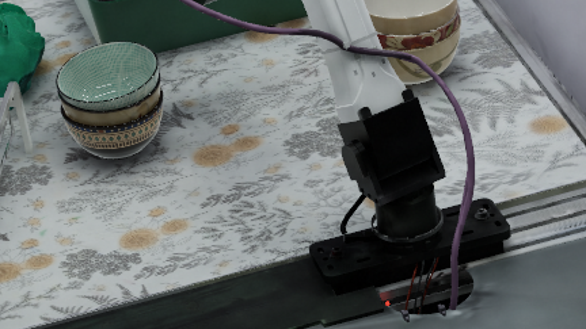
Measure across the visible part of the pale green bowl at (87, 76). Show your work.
Real size ≈ 11.6 cm
Edges: (55, 81), (158, 70)
Size in the image = √((158 − 55)² + (81 − 70)²) = 104 px
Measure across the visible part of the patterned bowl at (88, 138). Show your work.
Real size ≈ 9.8 cm
Edges: (72, 135), (161, 119)
Size in the image = √((161 − 72)² + (135 − 119)²) = 90 px
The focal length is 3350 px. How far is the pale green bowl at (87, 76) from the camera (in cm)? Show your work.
Distance from the camera = focal length × real size / size in the image = 3350 × 11.6 / 104 = 373.7 cm
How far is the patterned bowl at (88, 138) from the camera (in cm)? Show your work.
Distance from the camera = focal length × real size / size in the image = 3350 × 9.8 / 90 = 364.8 cm
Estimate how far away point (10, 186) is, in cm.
365.2
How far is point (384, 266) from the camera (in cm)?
340.5
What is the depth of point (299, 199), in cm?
356.8
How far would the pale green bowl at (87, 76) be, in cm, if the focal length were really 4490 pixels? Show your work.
Distance from the camera = focal length × real size / size in the image = 4490 × 11.6 / 104 = 500.8 cm
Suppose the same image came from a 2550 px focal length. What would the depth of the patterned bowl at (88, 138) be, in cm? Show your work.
Distance from the camera = focal length × real size / size in the image = 2550 × 9.8 / 90 = 277.7 cm
